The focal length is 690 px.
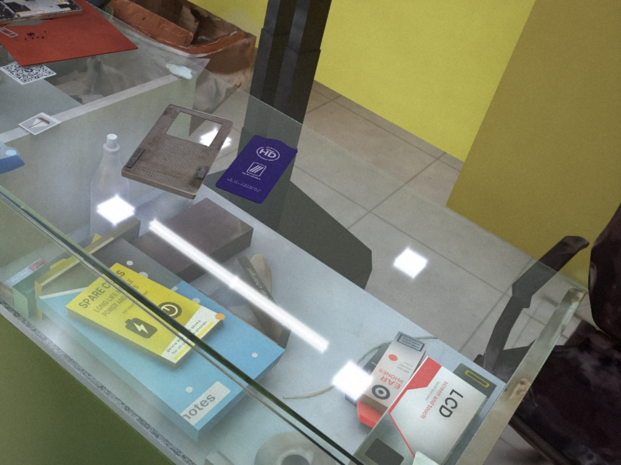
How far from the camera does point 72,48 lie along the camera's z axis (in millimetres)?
1137

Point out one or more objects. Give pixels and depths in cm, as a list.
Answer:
- purple screen guard card (267, 157): 101.9 cm
- red mat (70, 30): 118.0 cm
- grey perforated tray (168, 157): 95.8 cm

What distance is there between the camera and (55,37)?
1.152 meters

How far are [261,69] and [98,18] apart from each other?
0.561 meters

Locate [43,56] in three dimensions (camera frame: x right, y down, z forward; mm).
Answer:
(-426, -282, 1098)

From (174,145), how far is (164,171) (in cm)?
6.8

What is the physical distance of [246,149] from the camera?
40.32 inches

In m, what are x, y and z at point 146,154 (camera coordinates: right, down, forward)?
(-0.227, -0.108, 0.951)

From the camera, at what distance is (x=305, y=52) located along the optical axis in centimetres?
163.6

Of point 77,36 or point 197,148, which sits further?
point 77,36

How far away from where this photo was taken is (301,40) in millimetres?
1601

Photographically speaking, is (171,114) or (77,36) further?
(77,36)

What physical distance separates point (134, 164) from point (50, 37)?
0.377m

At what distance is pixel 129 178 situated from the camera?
2.995 feet

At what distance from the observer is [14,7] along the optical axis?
1181 mm

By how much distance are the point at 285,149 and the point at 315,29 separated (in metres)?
0.666

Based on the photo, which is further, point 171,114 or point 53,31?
point 53,31

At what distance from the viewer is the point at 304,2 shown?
61.20 inches
